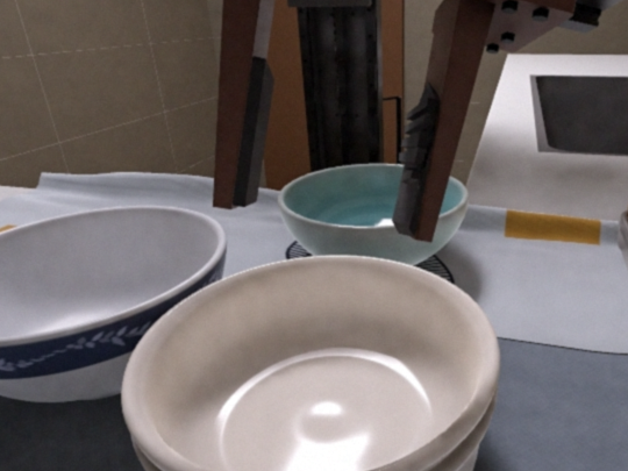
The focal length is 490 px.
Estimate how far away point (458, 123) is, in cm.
12.2
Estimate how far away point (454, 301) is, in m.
0.185
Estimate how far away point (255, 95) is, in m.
0.115
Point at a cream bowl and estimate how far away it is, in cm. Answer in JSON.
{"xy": [402, 375], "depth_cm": 19.9}
